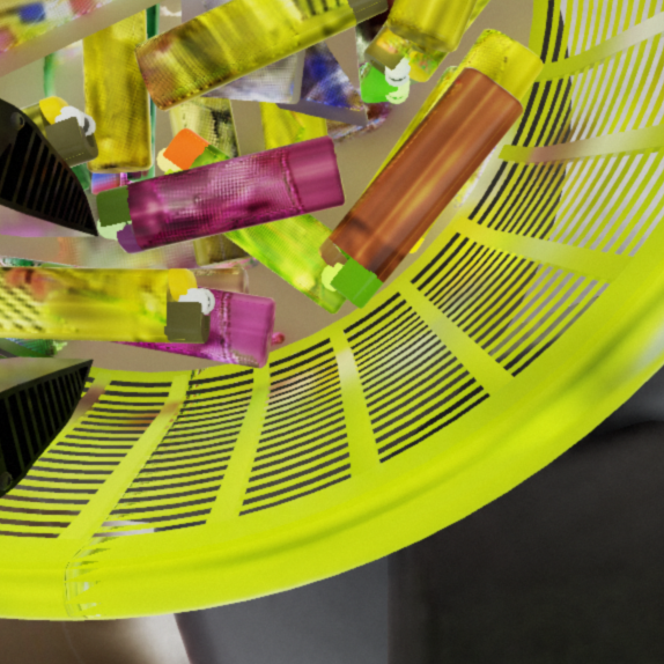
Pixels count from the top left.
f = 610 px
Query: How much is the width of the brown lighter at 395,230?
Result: A gripper closing on the brown lighter at 395,230 needs an opening of about 2.1 cm.
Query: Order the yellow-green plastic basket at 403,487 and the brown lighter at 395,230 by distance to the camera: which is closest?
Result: In this photo, of the yellow-green plastic basket at 403,487 and the brown lighter at 395,230, the one closer to the camera is the yellow-green plastic basket.
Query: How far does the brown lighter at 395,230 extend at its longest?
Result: At full length, the brown lighter at 395,230 measures close to 7.6 cm.
